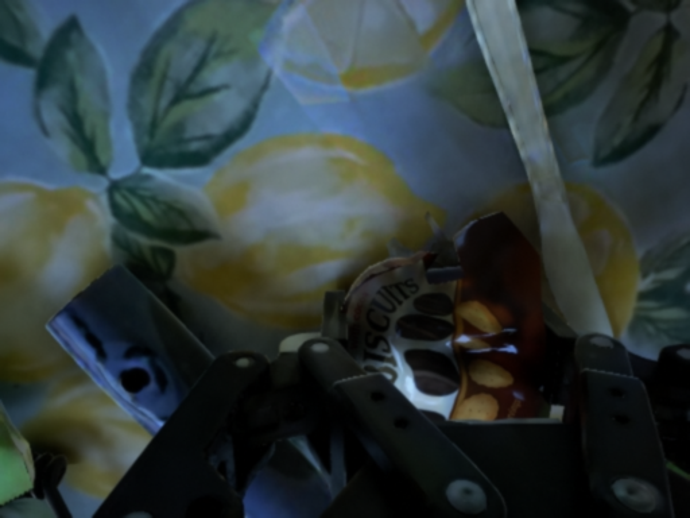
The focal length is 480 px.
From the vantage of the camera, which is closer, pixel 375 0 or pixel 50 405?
pixel 375 0

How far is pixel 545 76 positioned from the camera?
0.475 feet

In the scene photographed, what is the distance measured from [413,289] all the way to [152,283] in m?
0.091

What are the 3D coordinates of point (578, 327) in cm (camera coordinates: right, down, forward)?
(8.4, 2.4, 17.2)

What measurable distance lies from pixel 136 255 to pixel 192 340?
0.116 feet

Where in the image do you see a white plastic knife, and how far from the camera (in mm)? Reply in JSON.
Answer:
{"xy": [520, 87], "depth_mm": 143}

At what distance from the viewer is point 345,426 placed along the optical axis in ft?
0.315

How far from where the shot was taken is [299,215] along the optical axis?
159 millimetres

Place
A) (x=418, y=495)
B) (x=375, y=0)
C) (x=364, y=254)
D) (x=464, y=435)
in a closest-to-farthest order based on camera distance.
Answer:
(x=418, y=495)
(x=464, y=435)
(x=375, y=0)
(x=364, y=254)

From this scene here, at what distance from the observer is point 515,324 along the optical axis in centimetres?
13.6

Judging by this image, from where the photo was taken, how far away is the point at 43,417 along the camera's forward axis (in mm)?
184

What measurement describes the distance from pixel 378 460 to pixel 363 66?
11.0 centimetres

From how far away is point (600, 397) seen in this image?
0.093 metres

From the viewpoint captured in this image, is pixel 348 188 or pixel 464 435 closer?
pixel 464 435

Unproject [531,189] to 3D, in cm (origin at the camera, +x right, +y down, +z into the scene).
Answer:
(6.0, -2.2, 15.5)

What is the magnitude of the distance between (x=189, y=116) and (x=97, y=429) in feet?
0.413

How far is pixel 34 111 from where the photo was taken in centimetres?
14.7

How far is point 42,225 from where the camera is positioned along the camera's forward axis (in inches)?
6.23
